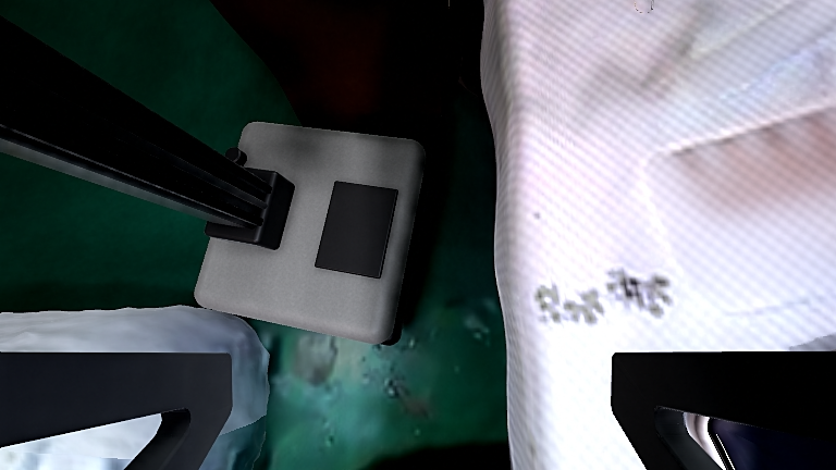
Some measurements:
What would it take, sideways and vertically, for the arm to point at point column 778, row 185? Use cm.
Right by 19.1 centimetres and up by 5.8 centimetres.

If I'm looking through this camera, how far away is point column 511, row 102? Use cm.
Roughly 22.6 centimetres.

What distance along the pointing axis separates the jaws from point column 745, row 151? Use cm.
Roughly 10.8 centimetres.

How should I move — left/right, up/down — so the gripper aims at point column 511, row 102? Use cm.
Right by 6.1 centimetres and up by 11.8 centimetres.

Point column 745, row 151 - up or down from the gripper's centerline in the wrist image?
Up.

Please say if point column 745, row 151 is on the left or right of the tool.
Right.

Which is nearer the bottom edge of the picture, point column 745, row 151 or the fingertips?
The fingertips.

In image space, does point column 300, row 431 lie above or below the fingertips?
Below.

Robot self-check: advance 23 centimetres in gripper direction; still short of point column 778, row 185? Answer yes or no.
No.

